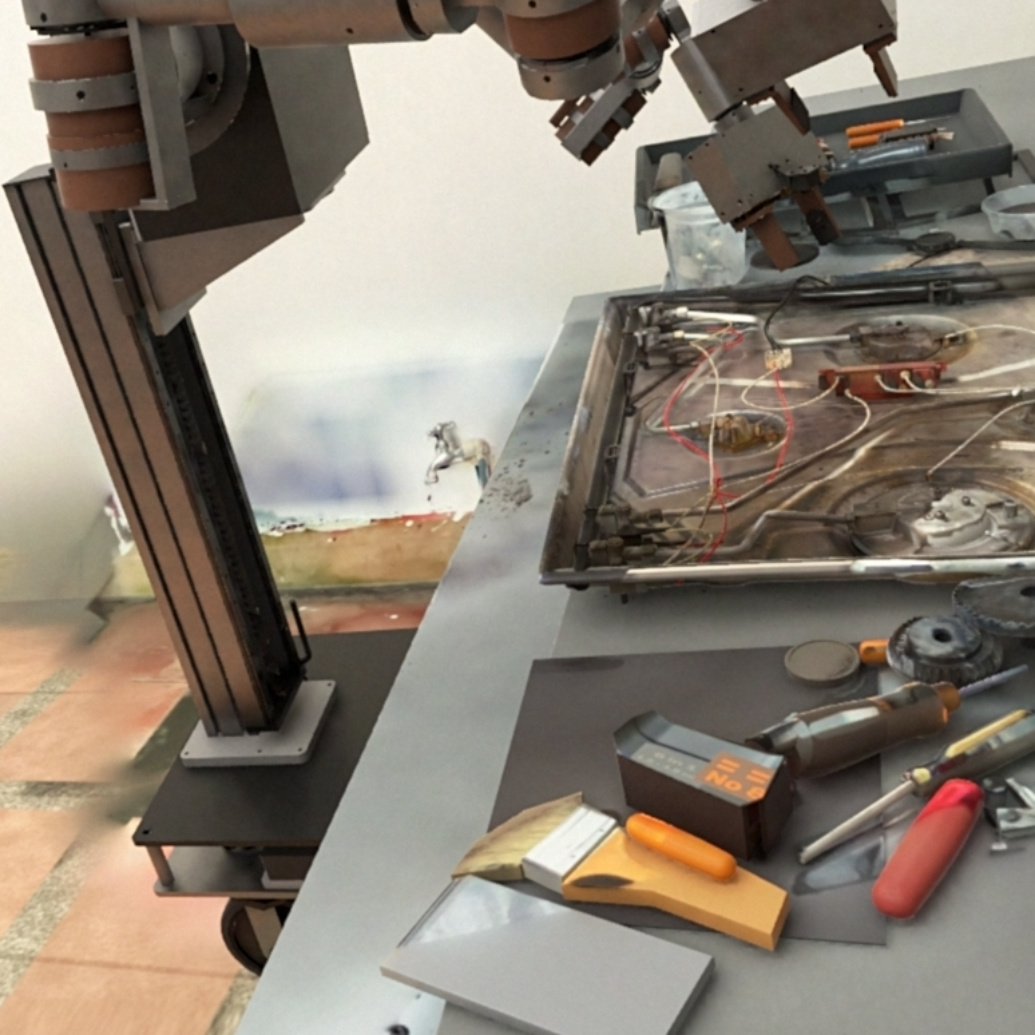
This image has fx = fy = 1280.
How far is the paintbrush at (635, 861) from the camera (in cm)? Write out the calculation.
Physical size: about 17.5 cm
Opposite edges: (493, 830), (788, 896)
Apparent size = sqrt((788 - 493)^2 + (896 - 830)^2) = 302 px
Distance from the camera = focal length * physical size / apparent size = 1280 * 17.5 / 302 = 74.2 cm
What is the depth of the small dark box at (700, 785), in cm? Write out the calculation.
Physical size: about 10.1 cm
Opposite edges: (616, 756), (788, 817)
Apparent size = sqrt((788 - 616)^2 + (817 - 756)^2) = 182 px
Distance from the camera = focal length * physical size / apparent size = 1280 * 10.1 / 182 = 71.0 cm
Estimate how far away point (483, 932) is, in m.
0.698
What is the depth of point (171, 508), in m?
1.573
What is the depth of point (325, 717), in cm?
180.3
